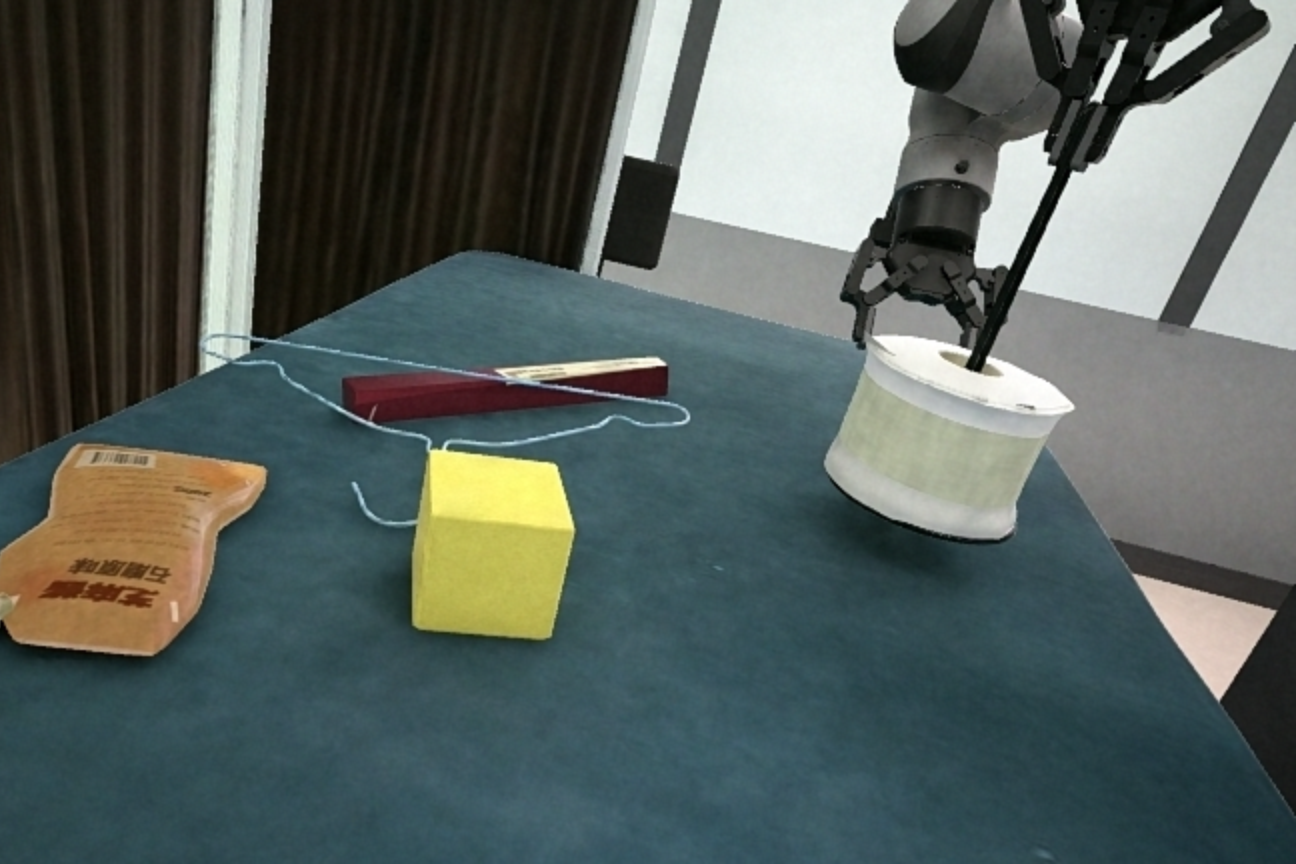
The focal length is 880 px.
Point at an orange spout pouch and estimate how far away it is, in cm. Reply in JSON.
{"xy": [117, 591], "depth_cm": 40.5}
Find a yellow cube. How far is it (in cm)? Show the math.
Pixel: (497, 555)
Edges: (482, 633), (503, 458)
Size in pixels = √((503 - 482)² + (633 - 458)²) = 176 px
Physical size ≈ 9.4 cm
Depth = focal length · physical size / size in pixels = 880 · 9.4 / 176 = 47.0 cm
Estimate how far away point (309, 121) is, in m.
1.282
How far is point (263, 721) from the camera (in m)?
0.373
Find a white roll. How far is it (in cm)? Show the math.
Pixel: (939, 421)
Edges: (919, 525), (969, 371)
Size in pixels = √((969 - 919)² + (525 - 371)²) = 162 px
Physical size ≈ 10.5 cm
Depth = focal length · physical size / size in pixels = 880 · 10.5 / 162 = 57.0 cm
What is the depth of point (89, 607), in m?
0.395
